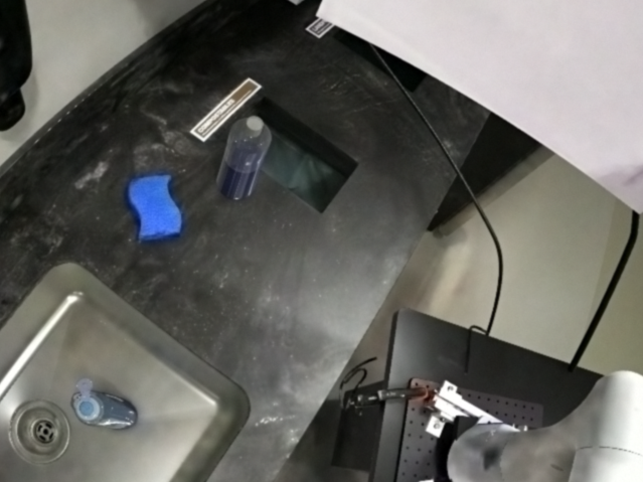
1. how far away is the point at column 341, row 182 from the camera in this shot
It's about 42.0 inches away.
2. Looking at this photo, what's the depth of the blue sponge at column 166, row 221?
Maybe 29.8 inches.
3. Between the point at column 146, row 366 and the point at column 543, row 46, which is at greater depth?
It's the point at column 146, row 366.
